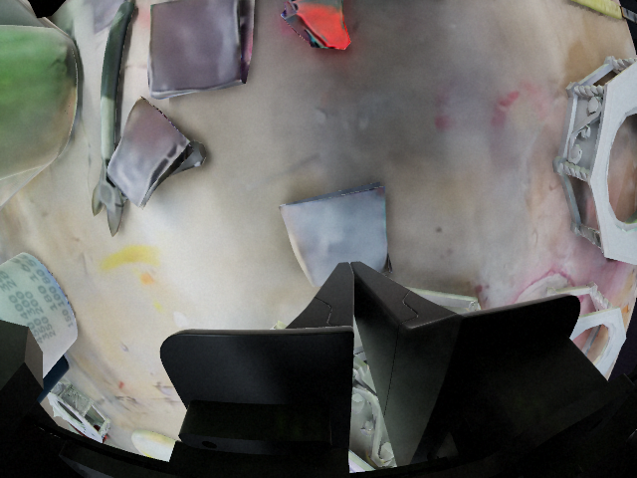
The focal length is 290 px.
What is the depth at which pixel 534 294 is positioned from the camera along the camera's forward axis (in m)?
0.155

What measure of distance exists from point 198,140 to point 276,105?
0.152ft

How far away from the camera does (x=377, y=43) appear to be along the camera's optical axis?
4.45 inches

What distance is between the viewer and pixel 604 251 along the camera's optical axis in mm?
102

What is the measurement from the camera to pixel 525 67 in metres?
0.105

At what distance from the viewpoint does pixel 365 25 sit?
0.361 ft

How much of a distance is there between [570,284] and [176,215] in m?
0.266

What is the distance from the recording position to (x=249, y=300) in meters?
0.177

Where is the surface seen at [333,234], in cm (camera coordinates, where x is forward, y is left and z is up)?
(14.0, -0.7, 0.2)

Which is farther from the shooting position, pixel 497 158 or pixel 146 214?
pixel 146 214

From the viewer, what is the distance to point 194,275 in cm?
17.4

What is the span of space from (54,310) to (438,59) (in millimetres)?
348

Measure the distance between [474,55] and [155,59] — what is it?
6.07 inches

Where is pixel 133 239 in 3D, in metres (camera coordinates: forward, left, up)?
(0.170, 0.125, 0.000)

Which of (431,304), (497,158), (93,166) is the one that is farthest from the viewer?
(93,166)

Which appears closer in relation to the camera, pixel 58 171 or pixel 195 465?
pixel 195 465

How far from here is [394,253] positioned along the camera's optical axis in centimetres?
15.4
